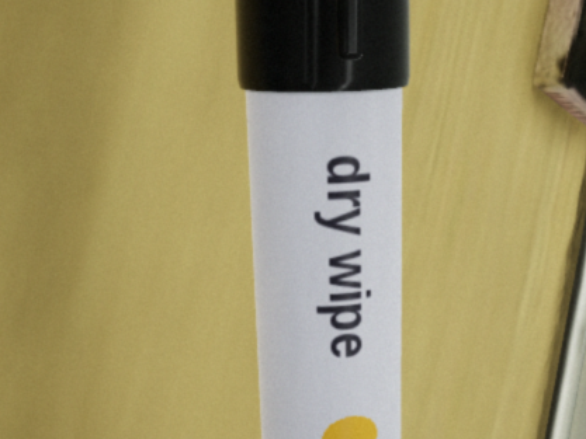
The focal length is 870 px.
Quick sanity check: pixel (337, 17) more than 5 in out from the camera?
no

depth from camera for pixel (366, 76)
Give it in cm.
8.6 cm or so.

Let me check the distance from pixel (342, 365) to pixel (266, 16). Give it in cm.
Close to 3.7 cm.

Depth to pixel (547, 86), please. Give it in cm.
About 27.5 cm.

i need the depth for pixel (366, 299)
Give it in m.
Estimated at 0.092 m.

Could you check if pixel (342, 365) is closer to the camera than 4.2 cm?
no

